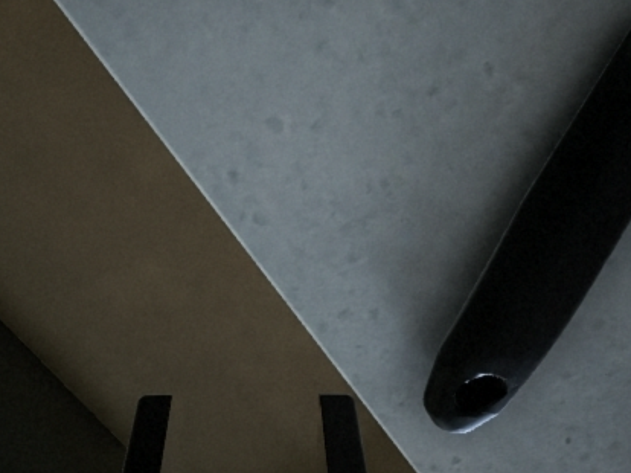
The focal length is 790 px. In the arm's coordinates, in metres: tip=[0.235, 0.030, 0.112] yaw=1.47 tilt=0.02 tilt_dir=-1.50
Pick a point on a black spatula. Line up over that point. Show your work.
Black spatula: pixel (628, 164)
Spot straight below the gripper: (259, 229)
Error right in the picture ≈ 0.092 m
Error up in the picture ≈ 0.027 m
Picture right, in the arm's axes = (cos(yaw), sin(yaw)) = (cos(1.47), sin(1.47)) = (0.101, 0.995)
Picture up, in the arm's axes = (-sin(yaw), cos(yaw)) = (-0.995, 0.101)
Move = error right · picture right + error up · picture up = 0.092 · (0.101, 0.995) + 0.027 · (-0.995, 0.101) = (-0.018, 0.094) m
Target = tip + move = (0.235, 0.030) + (-0.018, 0.094) = (0.217, 0.124) m
Distance to move = √((-0.018)² + 0.094²) = 0.096 m
Lined up already (within 0.02 m)? 0.096 ≥ 0.02, so no
